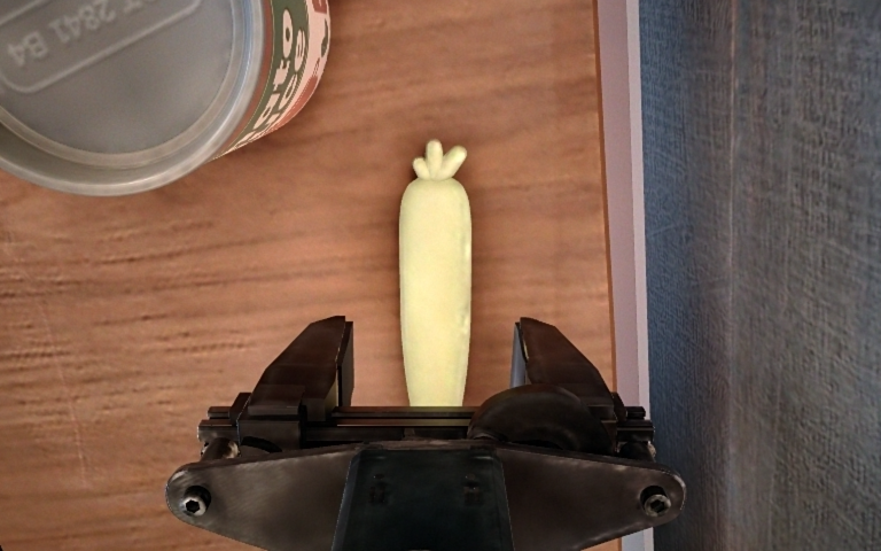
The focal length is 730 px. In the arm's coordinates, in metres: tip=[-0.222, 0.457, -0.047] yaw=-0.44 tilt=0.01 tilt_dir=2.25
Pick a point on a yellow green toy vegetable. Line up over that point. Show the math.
Yellow green toy vegetable: pixel (436, 321)
Spot straight below the gripper: (433, 334)
Offset right in the image ≈ 0.001 m
Offset up in the image ≈ 0.004 m
Image right, in the arm's axes = (cos(yaw), sin(yaw)) = (cos(-0.44), sin(-0.44)) = (0.905, -0.426)
Image up, in the arm's axes = (-sin(yaw), cos(yaw)) = (0.426, 0.905)
Move = offset right * image right + offset up * image up = 0.001 * (0.905, -0.426) + 0.004 * (0.426, 0.905) = (0.003, 0.003) m
Goal = tip + move = (-0.222, 0.457) + (0.003, 0.003) = (-0.219, 0.460) m
Length of the move = sqrt(0.003^2 + 0.003^2) = 0.004 m
Lined up before the move (within 0.02 m)? 0.004 < 0.02, so yes
